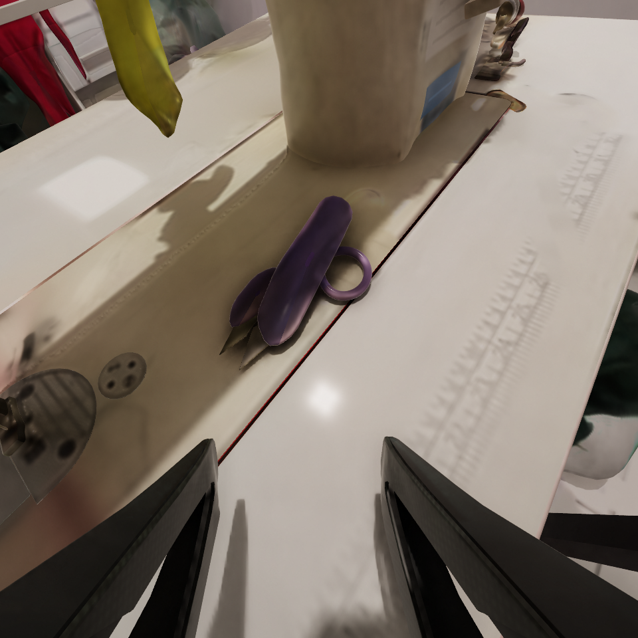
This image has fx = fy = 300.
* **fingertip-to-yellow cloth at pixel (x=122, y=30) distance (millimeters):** 183
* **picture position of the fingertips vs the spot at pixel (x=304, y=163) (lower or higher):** lower
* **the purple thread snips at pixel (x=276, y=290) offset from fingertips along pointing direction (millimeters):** 86
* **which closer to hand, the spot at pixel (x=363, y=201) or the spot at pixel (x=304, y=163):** spot at pixel (x=363, y=201)
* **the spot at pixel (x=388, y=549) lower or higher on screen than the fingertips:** lower
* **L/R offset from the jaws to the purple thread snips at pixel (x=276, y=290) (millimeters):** 10 to the left
